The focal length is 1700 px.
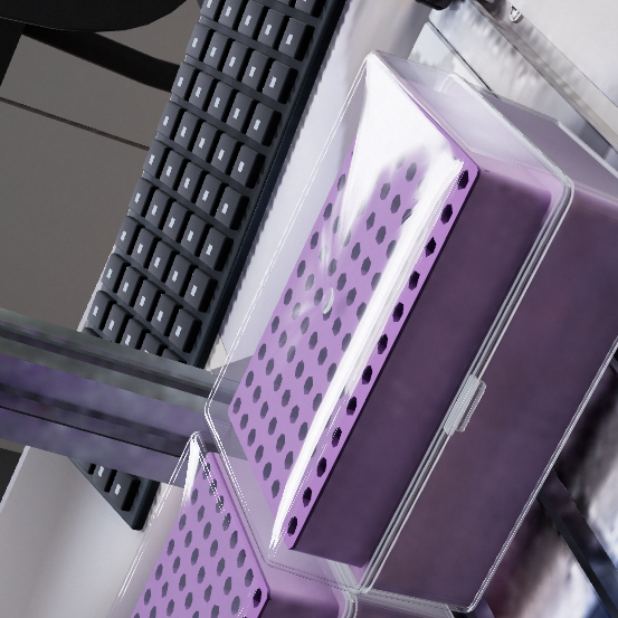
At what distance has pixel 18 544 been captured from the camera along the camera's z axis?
2.876ft

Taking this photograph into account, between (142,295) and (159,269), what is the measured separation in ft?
0.050

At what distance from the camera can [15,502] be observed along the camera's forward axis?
2.964 feet

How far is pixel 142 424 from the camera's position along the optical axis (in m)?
0.539

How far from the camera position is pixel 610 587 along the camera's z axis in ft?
1.356

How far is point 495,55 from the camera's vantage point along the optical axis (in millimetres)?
523

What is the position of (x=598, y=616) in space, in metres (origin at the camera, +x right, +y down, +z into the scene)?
(0.068, 0.072, 0.398)

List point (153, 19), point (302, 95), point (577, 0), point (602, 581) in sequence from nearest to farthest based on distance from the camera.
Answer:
point (602, 581), point (577, 0), point (302, 95), point (153, 19)

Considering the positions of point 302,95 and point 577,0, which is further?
point 302,95

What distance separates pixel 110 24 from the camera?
1.366 metres

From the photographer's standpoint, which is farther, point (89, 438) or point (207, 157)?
point (207, 157)

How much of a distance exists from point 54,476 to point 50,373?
0.342m

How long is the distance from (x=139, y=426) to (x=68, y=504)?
284 millimetres

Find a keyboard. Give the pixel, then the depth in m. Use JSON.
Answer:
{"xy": [145, 292], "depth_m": 0.740}

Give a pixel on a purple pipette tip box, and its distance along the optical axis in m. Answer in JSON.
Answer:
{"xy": [456, 197], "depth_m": 0.389}

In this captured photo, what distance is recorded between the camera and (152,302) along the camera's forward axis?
0.735m

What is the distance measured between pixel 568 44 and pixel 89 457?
197 mm

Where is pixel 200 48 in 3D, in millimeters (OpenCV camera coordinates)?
(-48, -114, 746)

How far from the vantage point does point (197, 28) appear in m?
0.752
